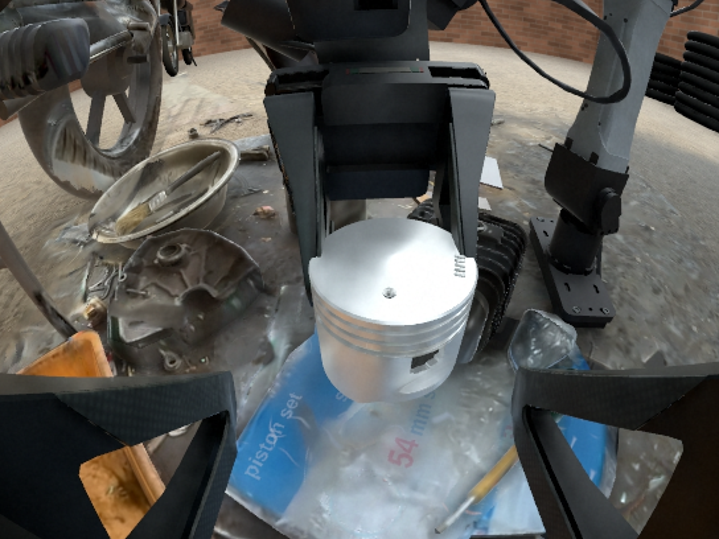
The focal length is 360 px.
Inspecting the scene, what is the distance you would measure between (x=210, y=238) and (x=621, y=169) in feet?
1.573

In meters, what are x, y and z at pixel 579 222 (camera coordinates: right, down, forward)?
(0.250, -0.051, 0.353)

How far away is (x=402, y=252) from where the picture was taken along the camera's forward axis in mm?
113

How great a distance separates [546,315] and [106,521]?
44.5 cm

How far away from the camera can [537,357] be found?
0.286 meters

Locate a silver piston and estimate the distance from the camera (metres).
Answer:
(370, 344), 0.100 metres

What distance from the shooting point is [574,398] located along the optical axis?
0.195ft

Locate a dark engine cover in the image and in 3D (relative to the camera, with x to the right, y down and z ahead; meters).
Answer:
(146,301), at (-0.239, 0.038, 0.353)

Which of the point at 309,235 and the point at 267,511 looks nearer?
the point at 309,235

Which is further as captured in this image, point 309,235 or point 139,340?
point 139,340

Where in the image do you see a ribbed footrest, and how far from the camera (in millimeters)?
[11, 52], 72 millimeters

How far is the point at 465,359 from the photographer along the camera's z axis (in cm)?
29.1

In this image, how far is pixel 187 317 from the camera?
1.126ft

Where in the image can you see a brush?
[138, 213]

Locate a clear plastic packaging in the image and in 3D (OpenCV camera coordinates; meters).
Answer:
[534, 329], at (0.164, 0.057, 0.308)

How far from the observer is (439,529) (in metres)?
0.193

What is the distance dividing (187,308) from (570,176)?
0.426 meters

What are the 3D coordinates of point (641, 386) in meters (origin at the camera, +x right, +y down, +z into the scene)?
(0.044, 0.019, 0.042)

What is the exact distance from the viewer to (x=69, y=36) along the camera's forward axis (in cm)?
9.0

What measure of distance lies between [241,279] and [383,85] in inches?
11.84

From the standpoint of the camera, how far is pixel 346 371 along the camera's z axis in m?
0.115

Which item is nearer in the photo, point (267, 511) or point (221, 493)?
point (221, 493)
